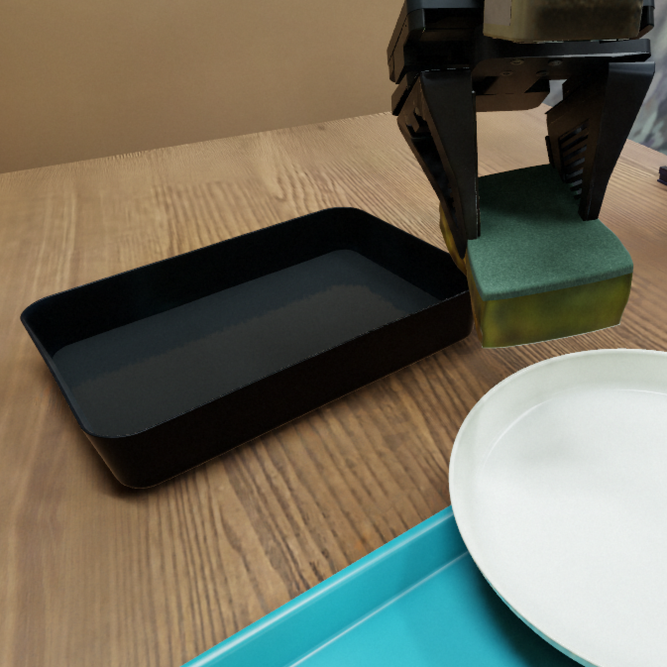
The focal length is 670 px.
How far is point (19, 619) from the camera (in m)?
0.301
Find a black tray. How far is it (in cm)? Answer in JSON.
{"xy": [335, 286], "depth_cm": 52.5}
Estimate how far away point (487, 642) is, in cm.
27.5
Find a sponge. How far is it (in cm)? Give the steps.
Position in the image: (542, 248)
Opposite edges: (466, 279), (610, 229)
Apparent size = √((610 − 466)² + (279 − 229)²) = 152 px
Actual size ≈ 6.5 cm
Depth = focal length × actual size ÷ apparent size = 670 × 6.5 ÷ 152 = 28.7 cm
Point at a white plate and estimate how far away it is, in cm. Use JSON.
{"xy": [612, 459], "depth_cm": 32.5}
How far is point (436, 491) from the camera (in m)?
0.351
